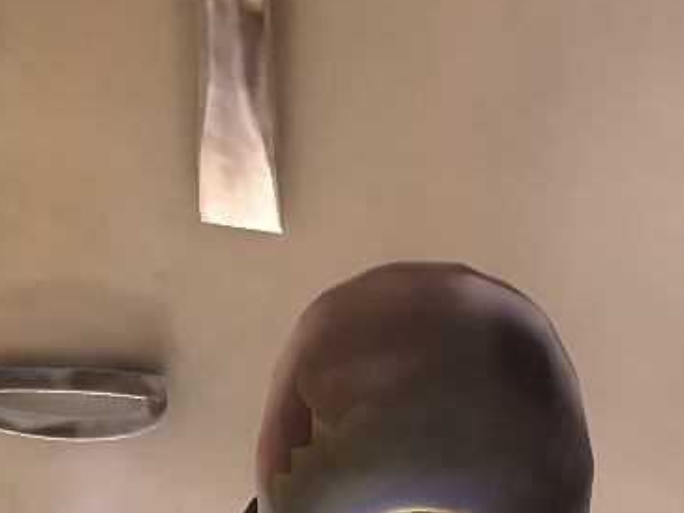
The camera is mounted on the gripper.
In the real scene, the putty knife near 429,459 and the chisel near 233,29 are separated by 6 inches, point to point.
The camera sees the chisel near 233,29 at a depth of 7 inches.
The estimated depth of the surface at 279,487 from the camera is 3 inches.
Going straight from the surface at 141,393 to the surface at 341,312 covers 8 inches.
Looking at the surface at 341,312 and the surface at 141,393, what sits nearer the lens is the surface at 341,312.
The image puts the surface at 248,109 at a depth of 8 inches.
